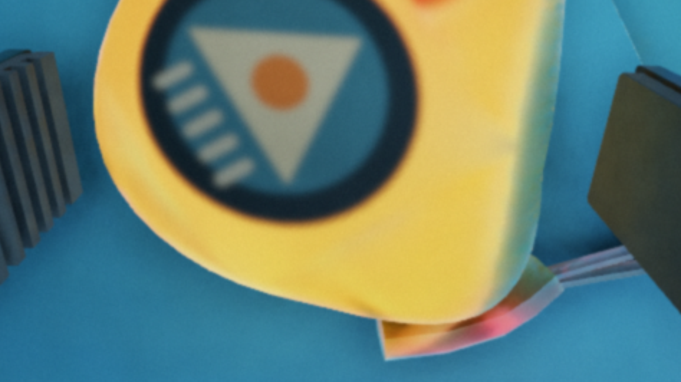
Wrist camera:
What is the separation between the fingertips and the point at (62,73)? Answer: Something like 56 millimetres.
